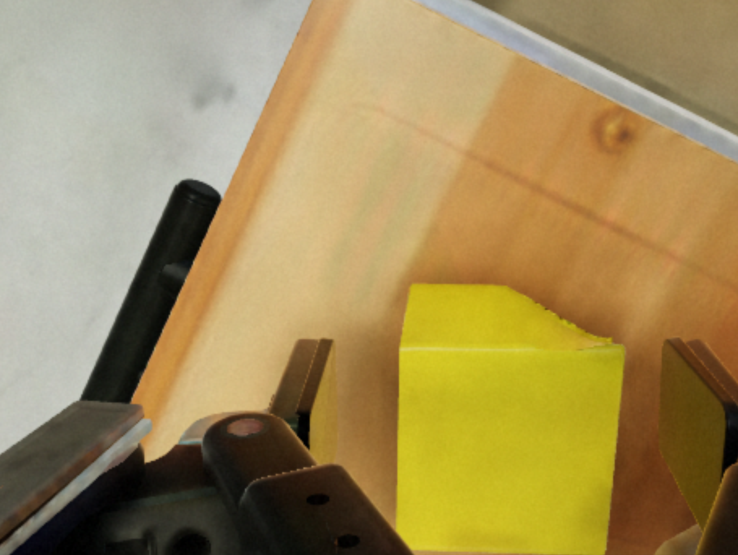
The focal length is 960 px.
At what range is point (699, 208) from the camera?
17.7 cm

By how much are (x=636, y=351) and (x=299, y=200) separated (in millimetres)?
72

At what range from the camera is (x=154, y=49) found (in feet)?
2.52

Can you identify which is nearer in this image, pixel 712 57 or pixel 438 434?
pixel 438 434

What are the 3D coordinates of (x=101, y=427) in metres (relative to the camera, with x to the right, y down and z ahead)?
(-0.033, 0.019, 0.125)

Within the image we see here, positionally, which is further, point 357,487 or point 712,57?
point 712,57

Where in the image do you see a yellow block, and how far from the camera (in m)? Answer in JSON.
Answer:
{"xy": [516, 422], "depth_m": 0.173}

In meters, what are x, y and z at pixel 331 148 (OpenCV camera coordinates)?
(-0.007, -0.025, 0.183)

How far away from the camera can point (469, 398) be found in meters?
0.17

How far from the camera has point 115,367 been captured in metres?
0.27

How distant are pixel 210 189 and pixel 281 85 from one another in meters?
0.08

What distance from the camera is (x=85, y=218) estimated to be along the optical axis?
816mm

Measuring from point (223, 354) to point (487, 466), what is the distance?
59 millimetres

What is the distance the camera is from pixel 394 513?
20.3 centimetres

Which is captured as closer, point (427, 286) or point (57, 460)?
point (57, 460)

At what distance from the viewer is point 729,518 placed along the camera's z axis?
3.82 inches

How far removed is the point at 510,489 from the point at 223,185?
642mm

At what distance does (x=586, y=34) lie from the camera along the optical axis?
245mm
